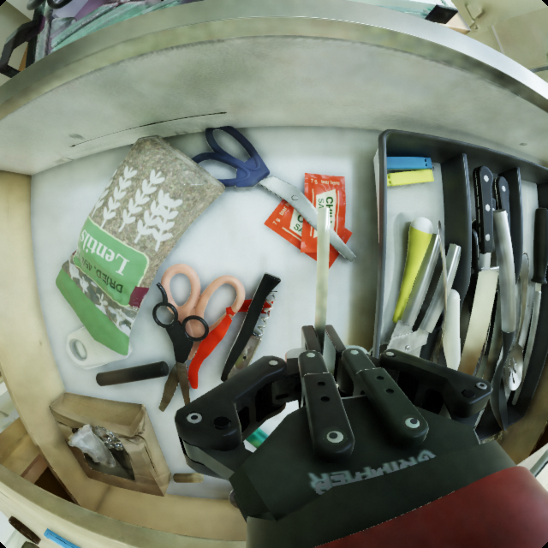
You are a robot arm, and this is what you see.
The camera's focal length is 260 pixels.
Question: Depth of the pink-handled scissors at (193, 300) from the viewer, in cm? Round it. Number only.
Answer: 25

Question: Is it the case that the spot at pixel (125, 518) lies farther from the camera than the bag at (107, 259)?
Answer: yes

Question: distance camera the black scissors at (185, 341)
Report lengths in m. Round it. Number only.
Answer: 0.26

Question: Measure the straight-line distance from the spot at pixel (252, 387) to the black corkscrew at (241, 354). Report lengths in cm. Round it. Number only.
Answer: 16

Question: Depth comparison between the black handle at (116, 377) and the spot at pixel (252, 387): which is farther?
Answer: black handle at (116, 377)

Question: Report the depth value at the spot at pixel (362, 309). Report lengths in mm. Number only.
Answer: 269

